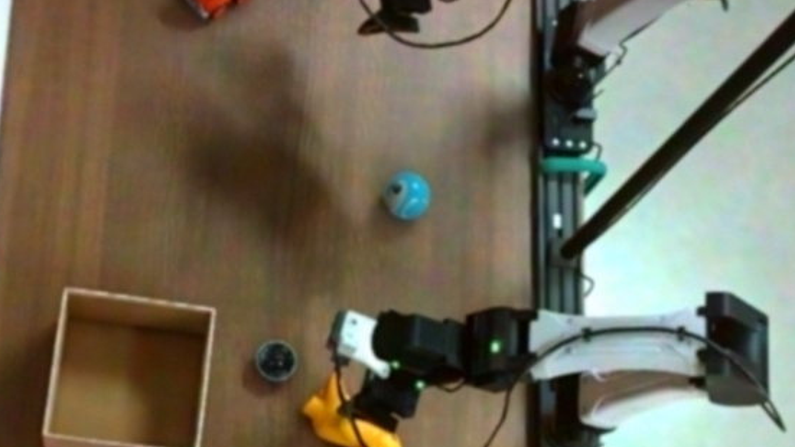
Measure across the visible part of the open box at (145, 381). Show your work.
Physical span ≈ 19.2 cm
Endpoints: (52, 369), (206, 389)
Span in the image = √((206 − 52)² + (389 − 369)²) = 155 px
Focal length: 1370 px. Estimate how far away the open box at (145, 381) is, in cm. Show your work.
Distance from the camera = focal length × physical span ÷ span in the image = 1370 × 19.2 ÷ 155 = 169.7 cm
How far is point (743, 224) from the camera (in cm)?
277.0
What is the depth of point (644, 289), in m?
2.703
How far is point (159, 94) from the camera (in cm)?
184.8
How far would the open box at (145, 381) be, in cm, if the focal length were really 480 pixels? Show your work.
Distance from the camera = focal length × physical span ÷ span in the image = 480 × 19.2 ÷ 155 = 59.5 cm
